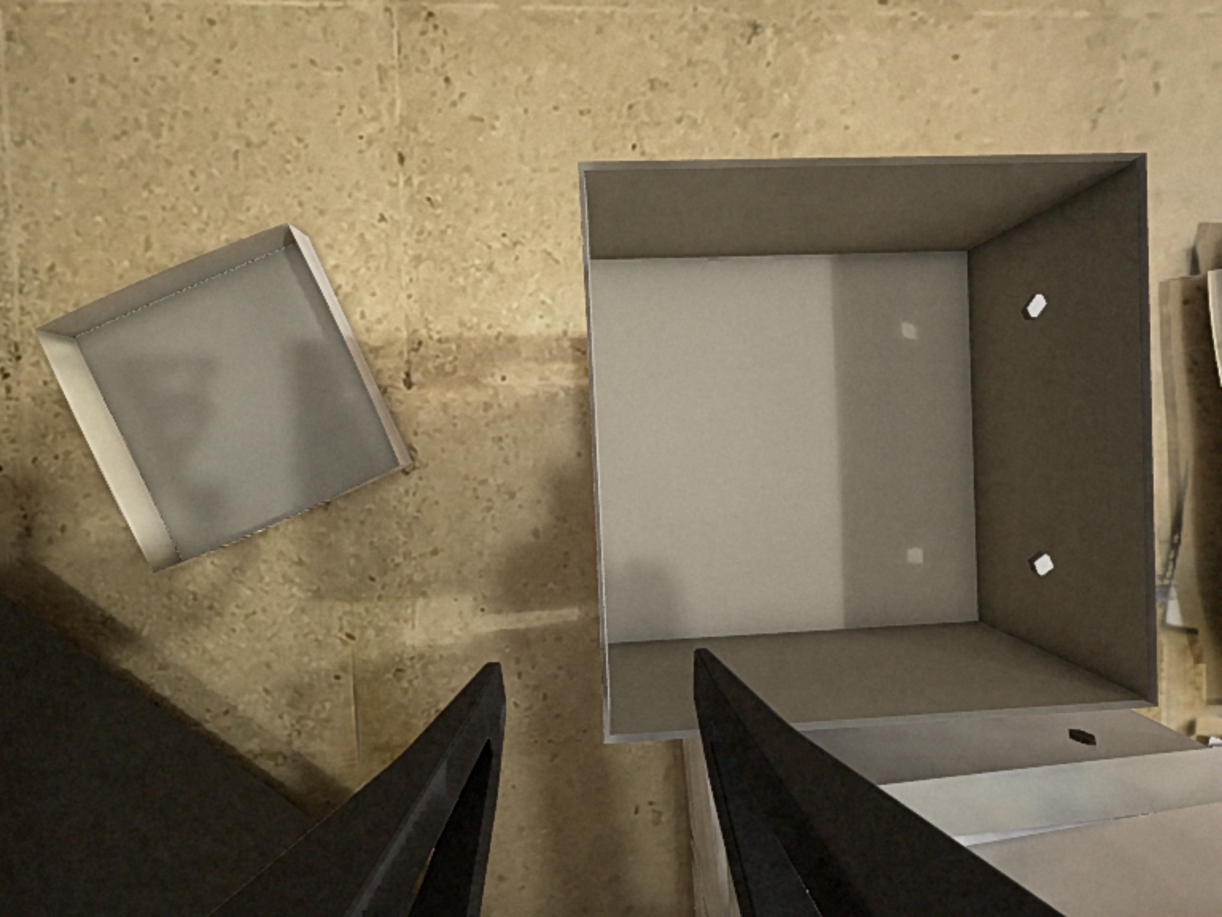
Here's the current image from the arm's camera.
What is the width of the box lid seen at (x=306, y=414)? Answer in inches. Answer in JSON.
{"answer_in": 8.5}
How do the box lid seen at (x=306, y=414) and the box seen at (x=754, y=413) compare, which is closer to the camera? Answer in JSON.
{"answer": "box"}
Give the 3D distance separating the box seen at (x=754, y=413) and the box lid seen at (x=306, y=414). Answer in inches. Answer in JSON.
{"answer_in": 13.7}
